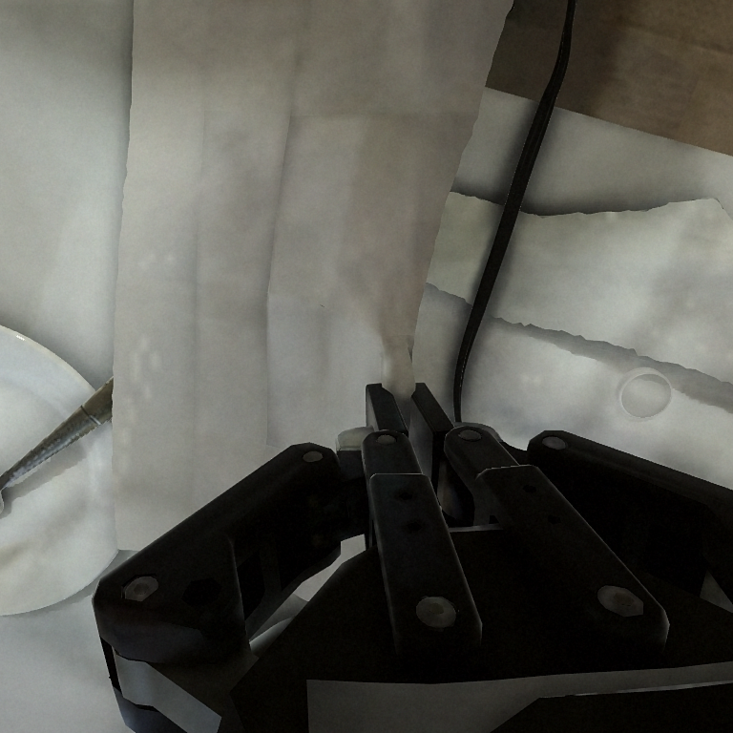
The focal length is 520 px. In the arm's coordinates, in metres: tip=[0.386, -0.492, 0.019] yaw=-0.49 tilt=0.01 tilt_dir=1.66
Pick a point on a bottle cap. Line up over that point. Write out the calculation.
Bottle cap: pixel (645, 389)
Going straight down, the gripper lands at: (365, 341)
Offset right in the picture ≈ 0.139 m
Offset up in the picture ≈ -0.030 m
Picture right, in the arm's axes = (cos(yaw), sin(yaw)) = (cos(-0.49), sin(-0.49)) = (0.882, -0.471)
Picture up, in the arm's axes = (-sin(yaw), cos(yaw)) = (0.471, 0.882)
Move = offset right · picture right + offset up · picture up = 0.139 · (0.882, -0.471) + (-0.030) · (0.471, 0.882) = (0.108, -0.092) m
New position = tip + move = (0.386, -0.492) + (0.108, -0.092) = (0.494, -0.584) m
Distance to move = √(0.108² + (-0.092)²) = 0.142 m
Lined up before moving (within 0.02 m)? 0.142 ≥ 0.02, so no
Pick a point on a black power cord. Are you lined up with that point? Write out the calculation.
Black power cord: pixel (562, 62)
Going straight down, the gripper lands at: (365, 341)
Offset right in the picture ≈ 0.087 m
Offset up in the picture ≈ 0.117 m
Picture right, in the arm's axes = (cos(yaw), sin(yaw)) = (cos(-0.49), sin(-0.49)) = (0.882, -0.471)
Picture up, in the arm's axes = (-sin(yaw), cos(yaw)) = (0.471, 0.882)
Move = offset right · picture right + offset up · picture up = 0.087 · (0.882, -0.471) + 0.117 · (0.471, 0.882) = (0.132, 0.062) m
New position = tip + move = (0.386, -0.492) + (0.132, 0.062) = (0.518, -0.430) m
Distance to move = √(0.132² + 0.062²) = 0.146 m
Lined up (within 0.02 m)? 0.146 ≥ 0.02, so no
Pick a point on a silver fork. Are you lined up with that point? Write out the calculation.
Silver fork: pixel (93, 412)
Going straight down, the gripper lands at: (365, 341)
Offset right in the picture ≈ -0.130 m
Offset up in the picture ≈ -0.028 m
Picture right, in the arm's axes = (cos(yaw), sin(yaw)) = (cos(-0.49), sin(-0.49)) = (0.882, -0.471)
Picture up, in the arm's axes = (-sin(yaw), cos(yaw)) = (0.471, 0.882)
Move = offset right · picture right + offset up · picture up = -0.130 · (0.882, -0.471) + (-0.028) · (0.471, 0.882) = (-0.128, 0.037) m
New position = tip + move = (0.386, -0.492) + (-0.128, 0.037) = (0.258, -0.455) m
Distance to move = √((-0.128)² + 0.037²) = 0.133 m
Lined up (within 0.02 m)? 0.133 ≥ 0.02, so no
